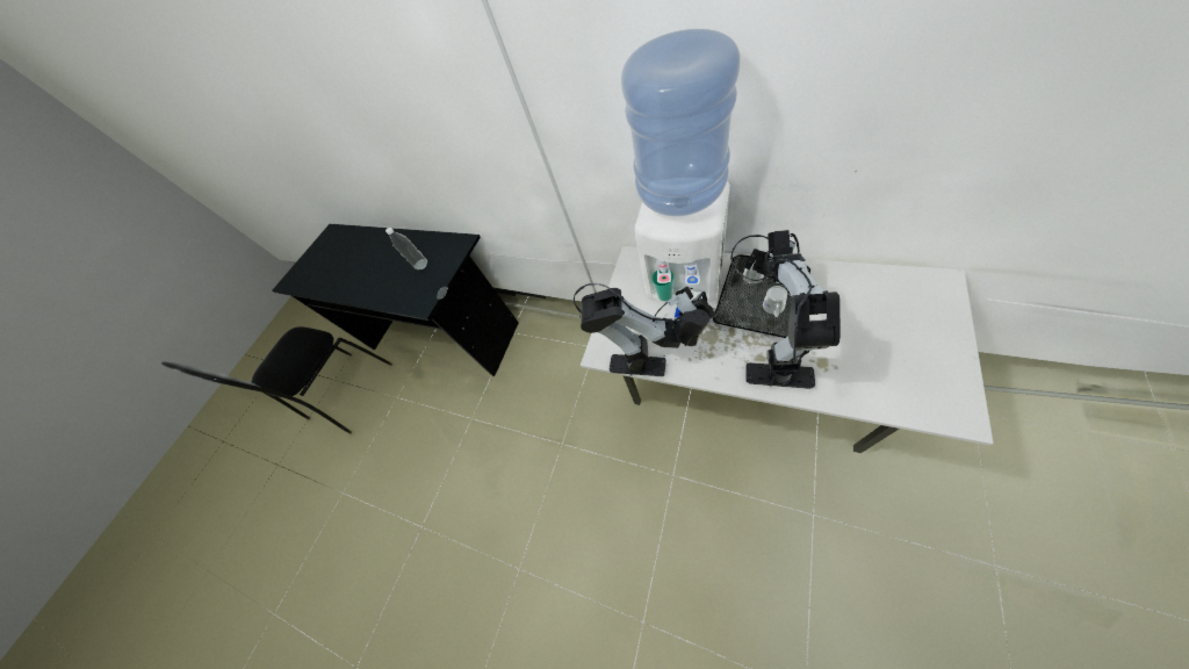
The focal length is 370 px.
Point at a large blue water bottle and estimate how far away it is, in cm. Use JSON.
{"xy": [677, 134], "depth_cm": 86.1}
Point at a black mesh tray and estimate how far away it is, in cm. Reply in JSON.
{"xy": [785, 323], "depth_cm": 129.0}
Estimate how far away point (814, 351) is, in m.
1.223
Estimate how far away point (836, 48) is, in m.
0.861
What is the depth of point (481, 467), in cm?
205.4
